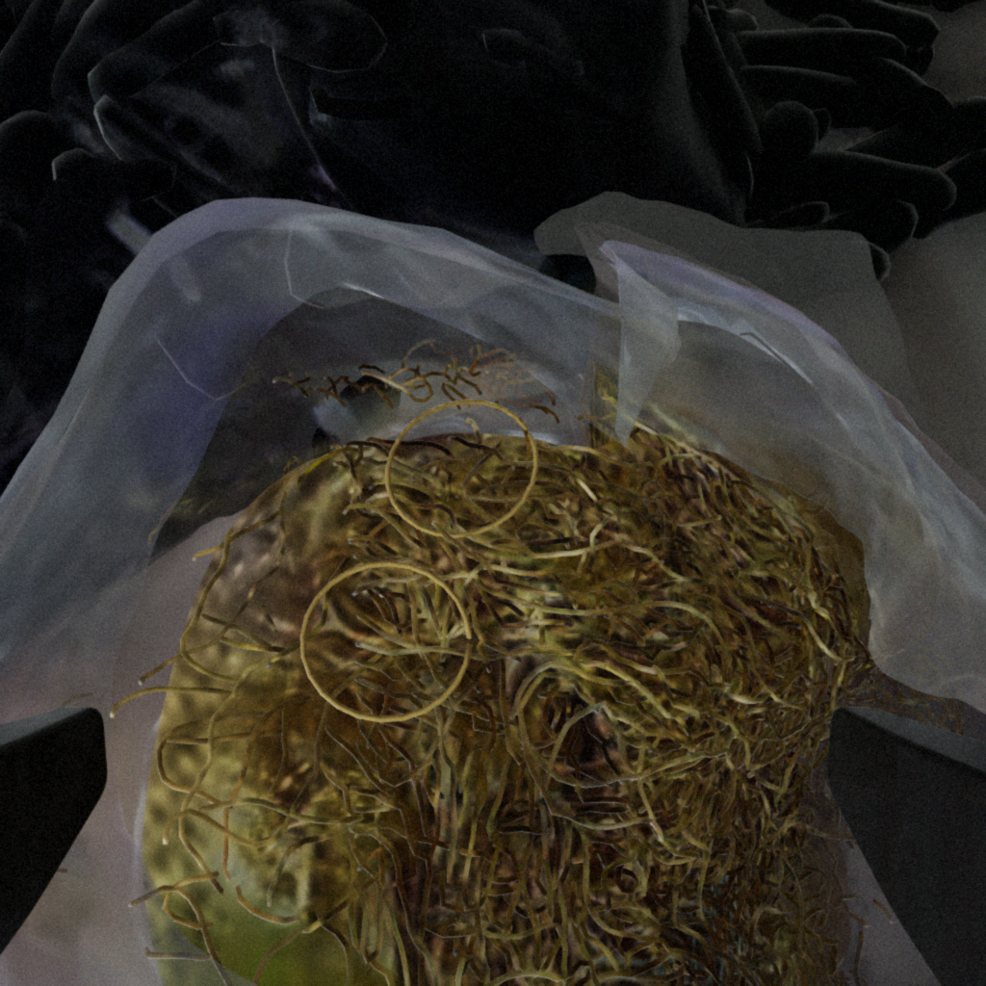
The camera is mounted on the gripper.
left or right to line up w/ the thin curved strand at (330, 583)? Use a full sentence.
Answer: Horizontally, the thin curved strand at (330, 583) is offset from the gripper to the left.
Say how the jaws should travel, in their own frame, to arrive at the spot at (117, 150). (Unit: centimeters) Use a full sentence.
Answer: Move the gripper 8.4 centimeters to the left, 10.0 centimeters up and 9.0 centimeters forward.
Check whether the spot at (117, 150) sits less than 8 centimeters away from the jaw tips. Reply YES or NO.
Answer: NO
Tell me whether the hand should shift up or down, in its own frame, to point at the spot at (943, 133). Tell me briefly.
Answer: It's up in the gripper's frame.
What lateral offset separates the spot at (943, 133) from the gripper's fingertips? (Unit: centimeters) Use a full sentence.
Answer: Seen from the wrist camera, the spot at (943, 133) is offset from the fingertips by 15.6 centimeters to the right.
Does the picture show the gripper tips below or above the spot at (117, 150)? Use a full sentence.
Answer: The gripper tips appear below the spot at (117, 150) in the picture.
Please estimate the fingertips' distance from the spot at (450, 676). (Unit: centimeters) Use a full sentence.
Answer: The straight-line distance between the gripper tips and the spot at (450, 676) is 4.1 centimeters.
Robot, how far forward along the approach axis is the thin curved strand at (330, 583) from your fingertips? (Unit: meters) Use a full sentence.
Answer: To be level with the thin curved strand at (330, 583), the gripper must still advance 0.046 meters.
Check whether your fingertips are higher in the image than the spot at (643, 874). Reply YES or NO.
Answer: YES.
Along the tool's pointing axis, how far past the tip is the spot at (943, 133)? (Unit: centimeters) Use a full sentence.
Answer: The axial distance from the jaws to the spot at (943, 133) is 16.7 centimeters.
